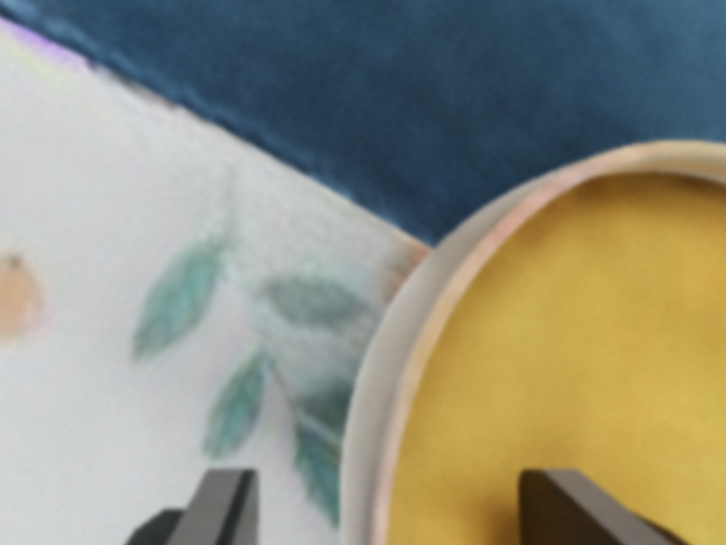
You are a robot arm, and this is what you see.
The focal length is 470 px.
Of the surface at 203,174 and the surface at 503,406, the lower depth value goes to the surface at 503,406.
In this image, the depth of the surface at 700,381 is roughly 9.4 cm.
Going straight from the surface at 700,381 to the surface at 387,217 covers 6.9 cm.
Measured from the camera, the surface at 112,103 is 9.6 cm away.
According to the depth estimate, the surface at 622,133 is 14.6 cm from the camera.
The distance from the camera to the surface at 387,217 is 12.3 cm.
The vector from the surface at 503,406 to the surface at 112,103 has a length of 9.9 cm.
